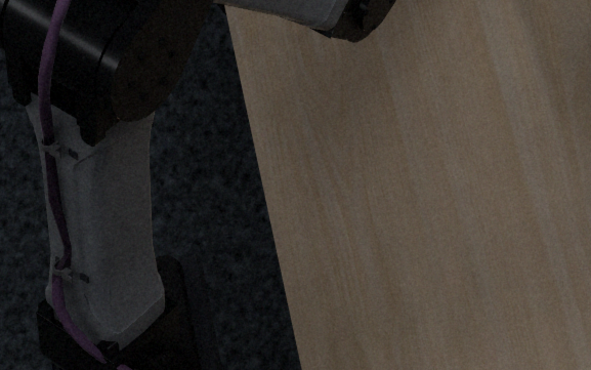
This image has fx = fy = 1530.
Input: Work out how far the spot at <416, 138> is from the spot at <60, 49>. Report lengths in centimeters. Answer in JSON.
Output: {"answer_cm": 40.3}
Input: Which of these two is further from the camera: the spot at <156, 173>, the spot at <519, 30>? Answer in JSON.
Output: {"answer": "spot at <156, 173>"}
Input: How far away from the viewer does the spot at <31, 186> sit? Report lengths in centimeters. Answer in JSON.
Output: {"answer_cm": 206.2}
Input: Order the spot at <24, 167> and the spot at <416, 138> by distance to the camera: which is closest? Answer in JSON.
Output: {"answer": "spot at <416, 138>"}
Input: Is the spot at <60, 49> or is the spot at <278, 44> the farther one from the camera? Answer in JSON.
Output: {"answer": "spot at <278, 44>"}
